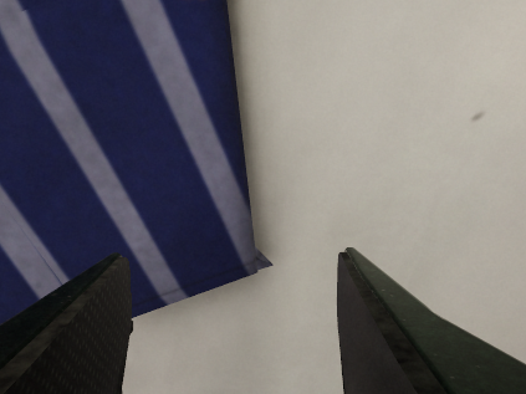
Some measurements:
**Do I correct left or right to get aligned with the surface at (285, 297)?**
right

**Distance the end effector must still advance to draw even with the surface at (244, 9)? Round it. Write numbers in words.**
four centimetres

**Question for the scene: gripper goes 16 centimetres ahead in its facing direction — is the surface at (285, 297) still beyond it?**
no

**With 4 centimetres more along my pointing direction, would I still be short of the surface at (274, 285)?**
yes

